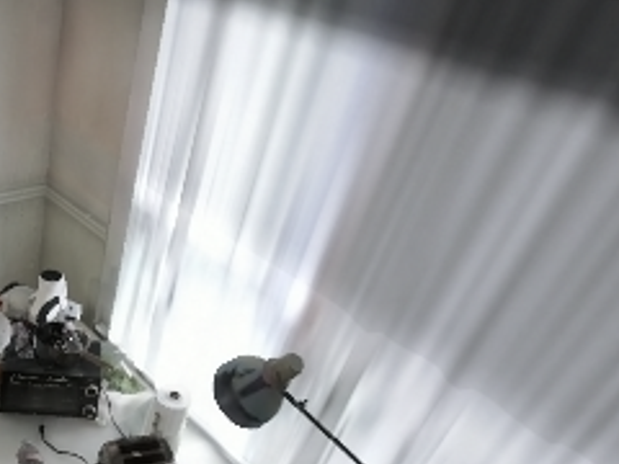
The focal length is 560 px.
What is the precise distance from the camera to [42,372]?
5.627 feet

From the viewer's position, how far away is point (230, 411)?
1463 millimetres

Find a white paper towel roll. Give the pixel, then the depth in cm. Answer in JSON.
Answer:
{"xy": [174, 403], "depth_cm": 173.4}

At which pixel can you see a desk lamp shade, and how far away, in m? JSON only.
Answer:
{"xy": [259, 385], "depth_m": 1.488}

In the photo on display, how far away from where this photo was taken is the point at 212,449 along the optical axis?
1978 mm

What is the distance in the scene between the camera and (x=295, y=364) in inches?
58.22
